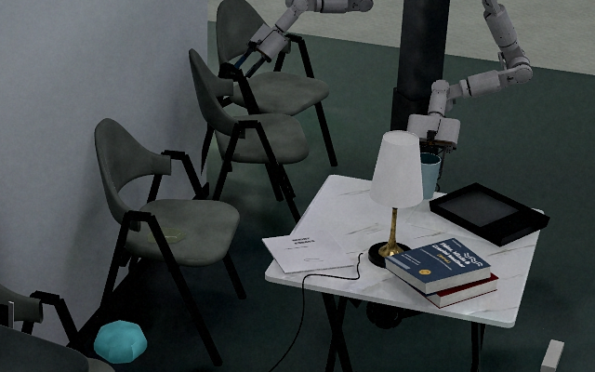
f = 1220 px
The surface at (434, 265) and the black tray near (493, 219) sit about 0.47 m from each other.
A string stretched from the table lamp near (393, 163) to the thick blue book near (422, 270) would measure 0.30 m.
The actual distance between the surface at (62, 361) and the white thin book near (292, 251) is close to 1.08 m.
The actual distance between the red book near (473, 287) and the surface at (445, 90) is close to 0.80 m.
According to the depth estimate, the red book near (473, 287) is 3.37 m from the camera.
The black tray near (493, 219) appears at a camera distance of 3.76 m.
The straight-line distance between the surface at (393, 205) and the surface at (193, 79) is 1.69 m.
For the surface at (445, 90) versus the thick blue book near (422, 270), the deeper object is the surface at (445, 90).
